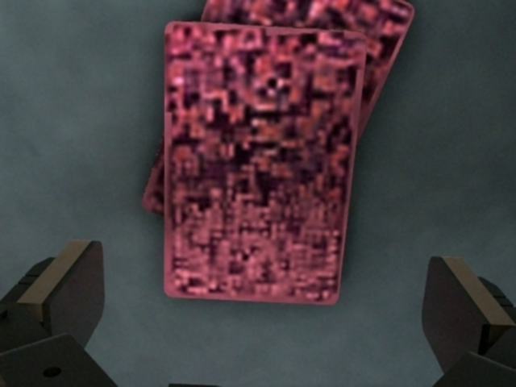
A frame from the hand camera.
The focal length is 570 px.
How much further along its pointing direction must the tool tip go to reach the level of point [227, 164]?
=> 3.0 centimeters
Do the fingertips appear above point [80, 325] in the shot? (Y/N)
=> Y
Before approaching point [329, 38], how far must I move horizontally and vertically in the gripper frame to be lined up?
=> right 1.9 centimeters; up 6.1 centimeters
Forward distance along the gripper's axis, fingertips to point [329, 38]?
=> 2.9 centimeters
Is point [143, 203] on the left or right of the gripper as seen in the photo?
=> left
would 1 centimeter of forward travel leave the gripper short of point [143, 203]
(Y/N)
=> Y
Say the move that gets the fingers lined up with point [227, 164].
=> left 1.2 centimeters; up 2.3 centimeters
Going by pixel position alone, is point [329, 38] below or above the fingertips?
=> above
